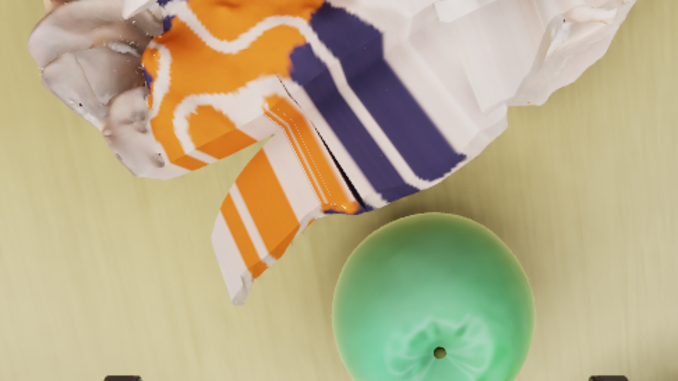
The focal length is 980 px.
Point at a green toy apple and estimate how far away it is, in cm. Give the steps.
Location: (396, 323)
Opposite edges: (343, 362), (524, 271)
Span in the image = √((524 − 343)² + (362 − 271)²) = 203 px
Physical span ≈ 7.6 cm
Depth = focal length × physical span / span in the image = 980 × 7.6 / 203 = 36.7 cm
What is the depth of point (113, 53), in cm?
31.6
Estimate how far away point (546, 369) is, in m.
0.430
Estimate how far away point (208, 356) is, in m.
0.429
